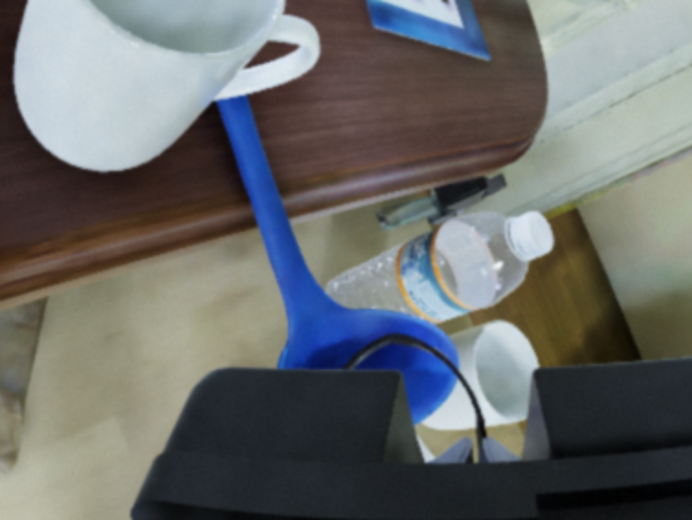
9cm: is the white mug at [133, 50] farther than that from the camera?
yes
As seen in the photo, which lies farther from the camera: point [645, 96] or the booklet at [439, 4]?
Point [645, 96] sits farther back.
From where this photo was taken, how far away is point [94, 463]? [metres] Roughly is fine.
Roughly 0.33m from the viewpoint.
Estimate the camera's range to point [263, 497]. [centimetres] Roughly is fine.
Looks like 4cm.
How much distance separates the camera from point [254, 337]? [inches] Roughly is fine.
I'd estimate 17in.
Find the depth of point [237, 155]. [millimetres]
About 265mm from the camera.
